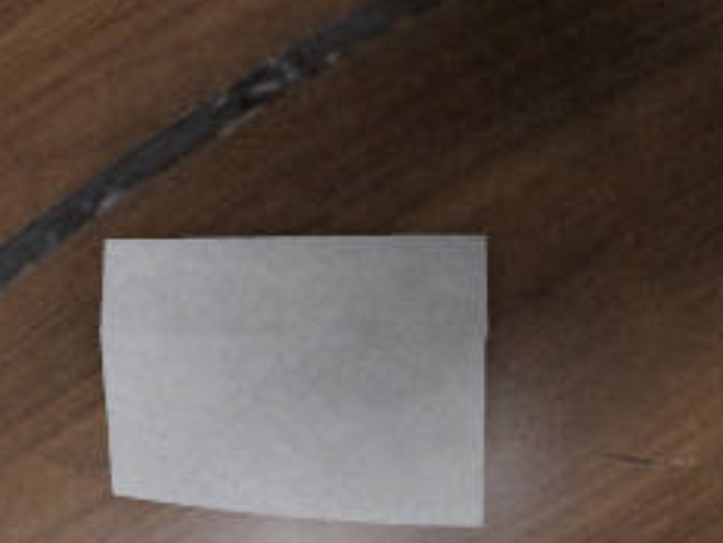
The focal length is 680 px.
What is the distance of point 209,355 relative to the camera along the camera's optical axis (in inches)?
9.92

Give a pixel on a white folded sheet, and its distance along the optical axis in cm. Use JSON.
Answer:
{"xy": [380, 454], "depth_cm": 24.6}

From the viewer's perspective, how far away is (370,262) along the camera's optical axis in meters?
0.246

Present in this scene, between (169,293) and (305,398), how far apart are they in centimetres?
6.6

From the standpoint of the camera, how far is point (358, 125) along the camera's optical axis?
25.0 centimetres

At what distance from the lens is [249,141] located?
0.256 metres

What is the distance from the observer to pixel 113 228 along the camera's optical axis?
0.263 m

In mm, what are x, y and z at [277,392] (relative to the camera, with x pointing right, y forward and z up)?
(-32, 250, -45)

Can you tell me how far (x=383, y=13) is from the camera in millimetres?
250

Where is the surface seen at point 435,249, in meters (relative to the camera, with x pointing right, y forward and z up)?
(0.027, 0.243, 0.008)

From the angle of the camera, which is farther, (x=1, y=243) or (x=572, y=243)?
(x=1, y=243)

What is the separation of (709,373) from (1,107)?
318mm

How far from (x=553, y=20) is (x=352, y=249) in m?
0.117

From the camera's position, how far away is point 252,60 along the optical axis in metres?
0.256

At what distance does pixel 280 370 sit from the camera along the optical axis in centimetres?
24.9

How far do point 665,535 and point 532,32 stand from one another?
0.668 feet
